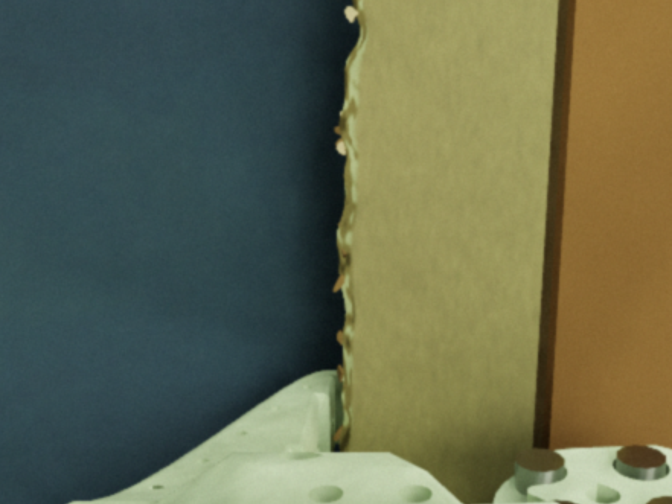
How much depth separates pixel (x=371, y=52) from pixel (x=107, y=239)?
Along the depth axis, pixel (x=107, y=239) lies beyond pixel (x=371, y=52) by 0.9 in.

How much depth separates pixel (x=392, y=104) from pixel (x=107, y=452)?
Along the depth axis, pixel (x=107, y=452) lies beyond pixel (x=392, y=104) by 1.3 in.

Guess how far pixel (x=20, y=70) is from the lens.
Pixel (x=20, y=70) has a depth from the camera of 6.1 in.

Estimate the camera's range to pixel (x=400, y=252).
The camera is separated from pixel (x=400, y=252) by 5.7 in.

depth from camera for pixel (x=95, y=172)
Pixel (x=95, y=172) appears at a camera distance of 6.4 in.

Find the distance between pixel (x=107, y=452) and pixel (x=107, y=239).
Pixel (x=107, y=239) lies at a distance from pixel (x=107, y=452) of about 1.4 in.

